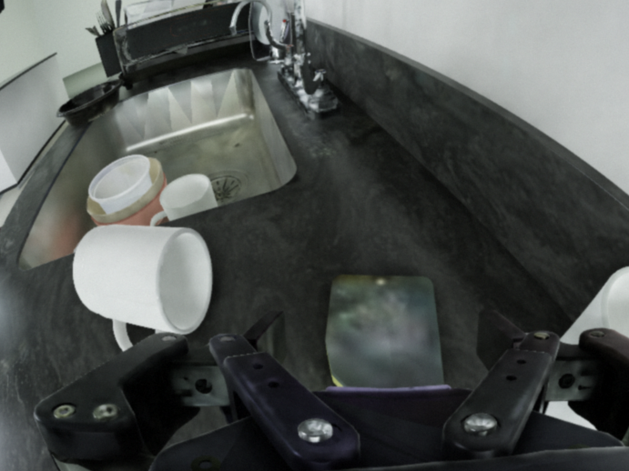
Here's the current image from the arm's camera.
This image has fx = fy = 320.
For this image, determine the depth of the round black dish at column 86, row 106. [cm] Number only. -> 53.0
please estimate depth for the black dish rack at column 200, row 32
[cm] Number only. -> 66.5
Check which of the tap spout at column 299, row 0 and the white mug at column 110, row 270 is farther from the camera. -> tap spout
Depth reading at the point at column 111, row 307 (cm)? Number only. -> 18.5
how far away is the point at column 224, row 18 from the camera in this shot
[cm] Number only. -> 66.2
